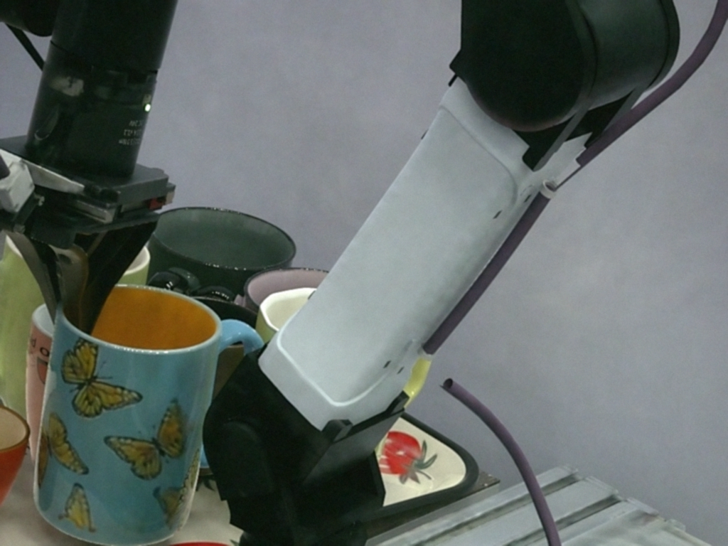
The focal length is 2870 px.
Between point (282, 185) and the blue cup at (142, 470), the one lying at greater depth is point (282, 185).
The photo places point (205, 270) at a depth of 6 ft.
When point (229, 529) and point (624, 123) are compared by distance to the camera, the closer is point (624, 123).
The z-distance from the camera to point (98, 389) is 5 ft.
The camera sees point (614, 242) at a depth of 6 ft.
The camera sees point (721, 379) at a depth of 5 ft.
